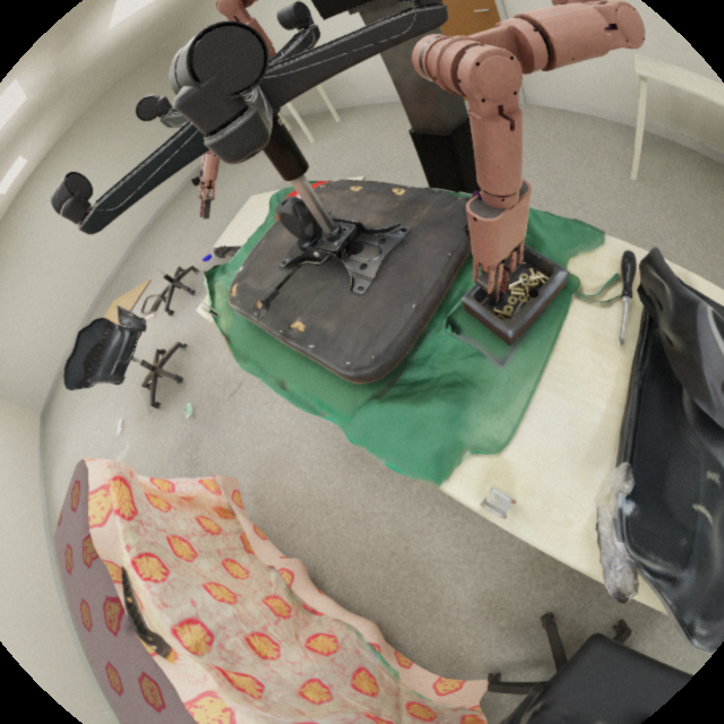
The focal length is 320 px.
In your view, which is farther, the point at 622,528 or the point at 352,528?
the point at 352,528

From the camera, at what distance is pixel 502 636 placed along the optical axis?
2.551 ft

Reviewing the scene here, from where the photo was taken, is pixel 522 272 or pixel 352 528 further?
pixel 352 528

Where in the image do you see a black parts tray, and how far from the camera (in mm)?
[552,289], 433 mm

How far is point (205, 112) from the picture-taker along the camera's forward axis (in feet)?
0.423

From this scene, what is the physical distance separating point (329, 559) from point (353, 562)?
114 millimetres

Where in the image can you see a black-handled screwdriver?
(627, 275)

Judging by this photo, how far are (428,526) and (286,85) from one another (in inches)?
52.51

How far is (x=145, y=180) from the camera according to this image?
0.984 feet

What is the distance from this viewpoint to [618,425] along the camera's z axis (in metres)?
0.346

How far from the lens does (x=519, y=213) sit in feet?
0.958

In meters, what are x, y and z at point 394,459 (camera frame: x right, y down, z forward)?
(0.049, 0.149, 0.462)

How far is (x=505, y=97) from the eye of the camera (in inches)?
6.83

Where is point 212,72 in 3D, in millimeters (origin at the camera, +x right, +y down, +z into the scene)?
(-85, -164, 110)

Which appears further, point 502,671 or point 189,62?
point 502,671

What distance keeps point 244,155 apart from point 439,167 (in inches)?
30.24

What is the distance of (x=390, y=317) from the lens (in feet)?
1.681

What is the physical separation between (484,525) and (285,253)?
3.688 ft

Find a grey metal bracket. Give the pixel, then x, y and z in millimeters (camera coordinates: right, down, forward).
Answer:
[499,507], at (189, 200, 373)

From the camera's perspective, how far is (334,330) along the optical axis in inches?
21.34
